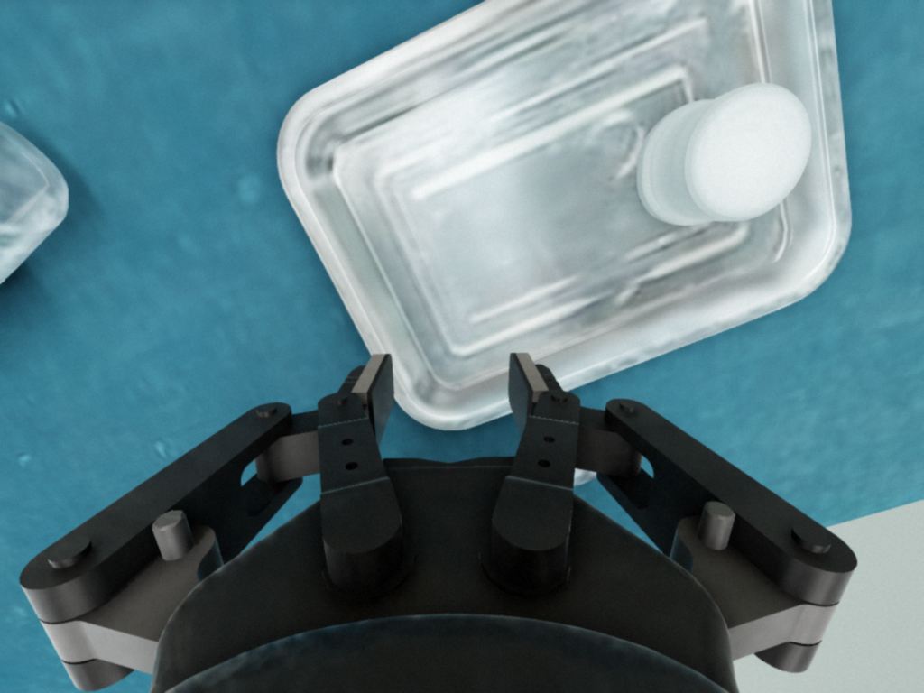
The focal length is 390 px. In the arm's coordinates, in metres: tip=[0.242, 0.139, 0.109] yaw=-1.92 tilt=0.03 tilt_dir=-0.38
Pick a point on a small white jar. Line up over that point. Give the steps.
Small white jar: at (667, 202)
Going straight down, the gripper lands at: (451, 328)
Offset right in the picture ≈ 0.106 m
Offset up in the picture ≈ 0.067 m
Picture right, in the arm's axes = (cos(yaw), sin(yaw)) = (cos(-1.92), sin(-1.92)) = (-0.342, -0.940)
Picture up, in the arm's axes = (-sin(yaw), cos(yaw)) = (0.940, -0.342)
Move = offset right · picture right + offset up · picture up = 0.106 · (-0.342, -0.940) + 0.067 · (0.940, -0.342) = (0.027, -0.123) m
Goal = tip + move = (0.242, 0.139) + (0.027, -0.123) = (0.269, 0.016) m
Length of the move = √(0.027² + (-0.123)²) = 0.126 m
Lined up before moving (within 0.02 m)? 0.126 ≥ 0.02, so no
